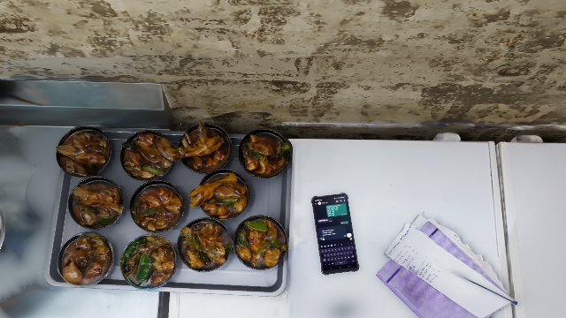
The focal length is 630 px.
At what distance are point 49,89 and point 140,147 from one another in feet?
0.682

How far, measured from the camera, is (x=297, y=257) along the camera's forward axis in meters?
1.273

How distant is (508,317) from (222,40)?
2.548 feet

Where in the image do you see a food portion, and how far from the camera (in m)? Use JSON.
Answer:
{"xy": [91, 146], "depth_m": 1.276}

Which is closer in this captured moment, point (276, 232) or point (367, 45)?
point (367, 45)

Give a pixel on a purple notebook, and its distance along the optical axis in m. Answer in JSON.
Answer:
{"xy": [424, 297], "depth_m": 1.230}

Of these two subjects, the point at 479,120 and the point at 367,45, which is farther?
the point at 479,120

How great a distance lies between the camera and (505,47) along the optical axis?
1079 millimetres

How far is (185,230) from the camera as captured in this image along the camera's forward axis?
1216mm

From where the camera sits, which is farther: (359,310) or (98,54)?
(359,310)

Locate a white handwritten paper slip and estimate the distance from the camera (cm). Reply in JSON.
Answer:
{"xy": [414, 253], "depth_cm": 125.5}

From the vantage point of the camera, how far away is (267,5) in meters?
0.959

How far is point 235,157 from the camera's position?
1330mm

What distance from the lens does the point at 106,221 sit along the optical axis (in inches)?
48.49

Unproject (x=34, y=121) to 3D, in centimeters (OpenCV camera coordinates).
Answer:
(-52.6, -7.9, 132.4)

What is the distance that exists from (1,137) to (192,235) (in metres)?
0.482

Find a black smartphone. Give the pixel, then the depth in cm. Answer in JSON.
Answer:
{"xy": [330, 223], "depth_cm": 128.4}

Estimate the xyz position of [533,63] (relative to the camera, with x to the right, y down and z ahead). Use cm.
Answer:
(45.4, -17.4, 113.6)

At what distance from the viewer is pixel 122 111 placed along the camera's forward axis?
1.260 metres

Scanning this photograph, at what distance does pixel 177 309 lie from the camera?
4.057ft

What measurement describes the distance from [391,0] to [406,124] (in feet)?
1.760
